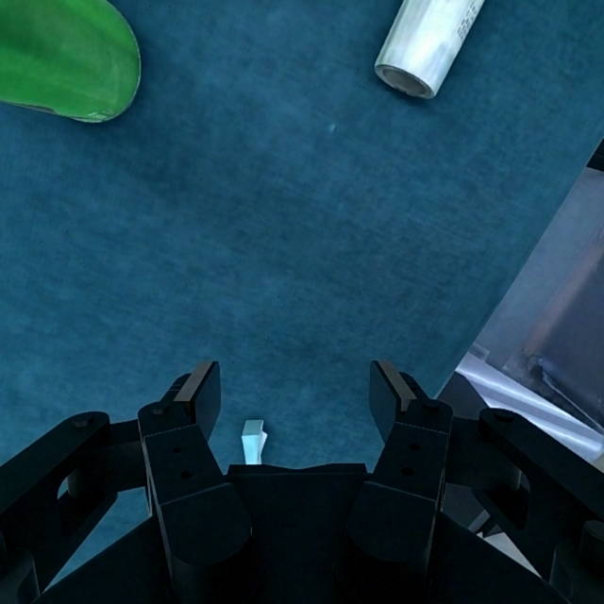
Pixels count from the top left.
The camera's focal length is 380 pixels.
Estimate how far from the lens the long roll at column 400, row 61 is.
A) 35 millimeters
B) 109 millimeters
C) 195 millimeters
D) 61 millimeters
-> C
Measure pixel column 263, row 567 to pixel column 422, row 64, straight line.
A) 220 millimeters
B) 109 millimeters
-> A
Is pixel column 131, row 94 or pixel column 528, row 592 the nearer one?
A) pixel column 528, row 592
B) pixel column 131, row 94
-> A
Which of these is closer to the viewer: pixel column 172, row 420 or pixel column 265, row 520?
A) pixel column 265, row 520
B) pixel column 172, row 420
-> A
